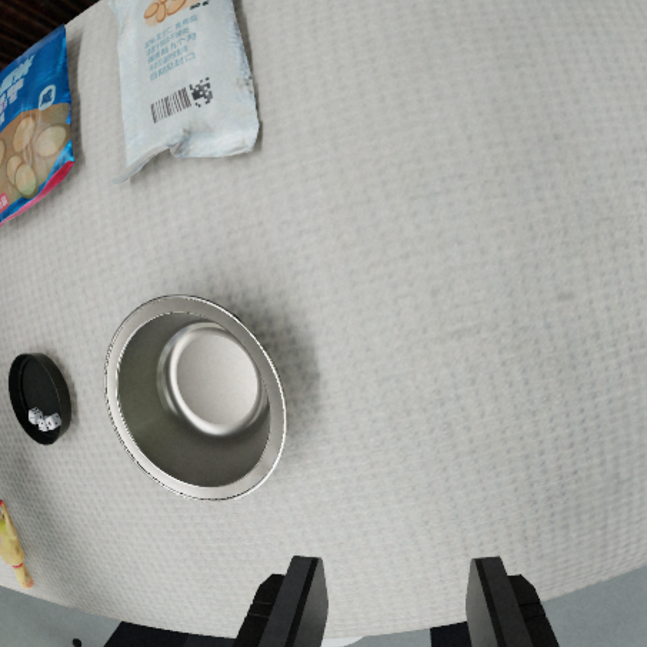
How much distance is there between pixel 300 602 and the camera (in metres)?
0.07

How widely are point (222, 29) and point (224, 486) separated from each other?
297 millimetres

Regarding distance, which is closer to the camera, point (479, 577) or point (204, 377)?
point (479, 577)

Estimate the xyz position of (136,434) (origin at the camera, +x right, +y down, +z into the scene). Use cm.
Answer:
(-12.8, 7.0, 24.1)

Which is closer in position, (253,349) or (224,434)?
(253,349)

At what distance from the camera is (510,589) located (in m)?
0.06

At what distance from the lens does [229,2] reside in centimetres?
21.8

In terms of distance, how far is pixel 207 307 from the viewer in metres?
0.21

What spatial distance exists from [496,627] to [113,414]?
25.2 cm

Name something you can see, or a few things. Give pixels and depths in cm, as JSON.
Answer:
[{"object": "blue snack bag", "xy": [22, 152], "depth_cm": 24.9}, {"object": "black dice container", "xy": [40, 370], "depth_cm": 30.1}, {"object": "yellow rubber chicken", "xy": [9, 553], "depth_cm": 33.9}, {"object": "white snack bag", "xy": [159, 17], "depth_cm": 21.7}]

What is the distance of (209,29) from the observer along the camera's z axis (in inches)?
8.41

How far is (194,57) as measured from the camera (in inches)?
8.63

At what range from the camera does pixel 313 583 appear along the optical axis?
0.251 feet

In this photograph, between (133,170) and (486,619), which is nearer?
(486,619)

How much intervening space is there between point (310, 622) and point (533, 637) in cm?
4.8

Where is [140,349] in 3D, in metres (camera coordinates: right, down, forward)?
(-0.121, 0.015, 0.244)

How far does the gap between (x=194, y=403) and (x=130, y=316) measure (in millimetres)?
81

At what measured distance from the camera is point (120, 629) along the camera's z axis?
1.509 feet
